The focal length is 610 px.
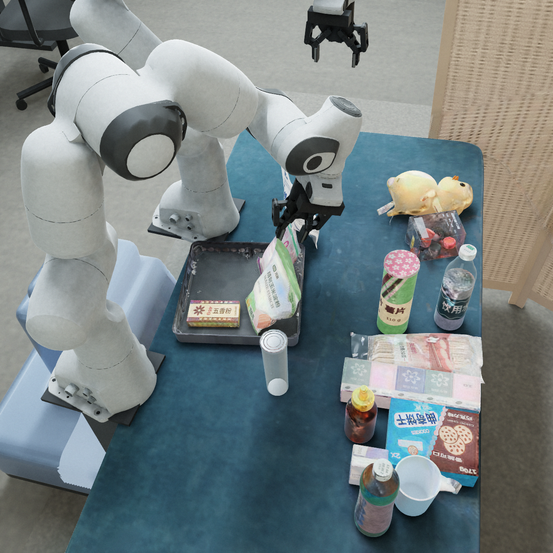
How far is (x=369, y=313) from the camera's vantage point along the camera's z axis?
53.85 inches

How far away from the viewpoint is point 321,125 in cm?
108.8

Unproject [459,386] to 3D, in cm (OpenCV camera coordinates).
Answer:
(35.5, 21.2, 118.7)

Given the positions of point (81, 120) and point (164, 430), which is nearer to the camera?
point (81, 120)

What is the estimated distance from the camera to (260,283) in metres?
1.336

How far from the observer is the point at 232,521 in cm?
108.7

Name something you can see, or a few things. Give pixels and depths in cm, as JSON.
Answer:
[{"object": "drink bottle", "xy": [372, 490], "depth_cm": 94.0}, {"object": "yellow plush toy", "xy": [421, 197], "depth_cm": 145.5}]

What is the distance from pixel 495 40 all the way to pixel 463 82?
14.2cm

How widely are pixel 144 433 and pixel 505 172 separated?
1342 mm

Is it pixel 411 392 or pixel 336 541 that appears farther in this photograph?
pixel 411 392

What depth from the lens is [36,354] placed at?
187.3 cm

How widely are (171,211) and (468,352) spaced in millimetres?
772

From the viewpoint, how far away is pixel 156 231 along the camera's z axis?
5.091 ft

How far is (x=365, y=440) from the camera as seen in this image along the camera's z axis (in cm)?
115.9

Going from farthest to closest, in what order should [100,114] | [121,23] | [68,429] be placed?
[68,429], [121,23], [100,114]

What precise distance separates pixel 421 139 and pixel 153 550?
1278 mm

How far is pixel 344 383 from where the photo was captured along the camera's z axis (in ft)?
3.943

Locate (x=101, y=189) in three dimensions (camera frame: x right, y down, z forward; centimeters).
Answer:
(-24.7, -12.3, 86.4)
